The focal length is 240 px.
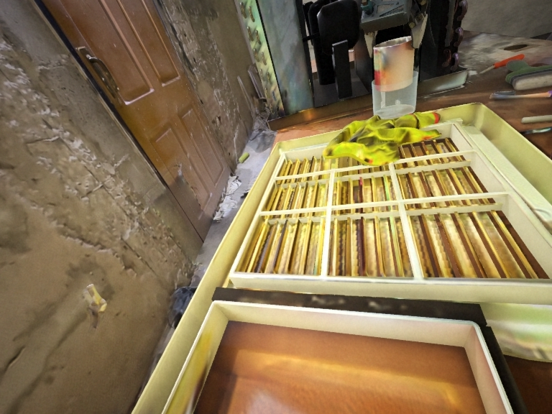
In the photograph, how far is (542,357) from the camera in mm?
164

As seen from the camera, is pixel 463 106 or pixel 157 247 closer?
pixel 463 106

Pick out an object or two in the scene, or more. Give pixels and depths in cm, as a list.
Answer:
- brown door [151,109]: 131.7 cm
- white rimmed cup [391,58]: 46.5 cm
- yellow-green cloth [369,146]: 36.9 cm
- green paint brush [538,76]: 45.3 cm

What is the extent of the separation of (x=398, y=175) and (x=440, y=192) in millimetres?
65

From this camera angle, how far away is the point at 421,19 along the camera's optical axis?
1.383ft

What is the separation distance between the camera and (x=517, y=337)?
176 mm

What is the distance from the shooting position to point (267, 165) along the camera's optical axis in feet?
1.523

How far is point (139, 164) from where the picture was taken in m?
1.181

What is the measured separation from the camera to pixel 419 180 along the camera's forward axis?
347 millimetres

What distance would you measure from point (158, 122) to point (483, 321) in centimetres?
155.1

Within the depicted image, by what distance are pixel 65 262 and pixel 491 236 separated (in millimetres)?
1090

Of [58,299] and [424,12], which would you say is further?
[58,299]

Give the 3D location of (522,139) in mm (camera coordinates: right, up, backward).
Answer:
(308, 84, -295)

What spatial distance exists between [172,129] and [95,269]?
946 millimetres

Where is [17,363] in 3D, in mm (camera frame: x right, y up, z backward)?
(-701, -424, -643)

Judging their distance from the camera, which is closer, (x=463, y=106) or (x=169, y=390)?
(x=169, y=390)

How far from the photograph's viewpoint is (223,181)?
6.746 feet

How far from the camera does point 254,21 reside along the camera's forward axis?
55.8cm
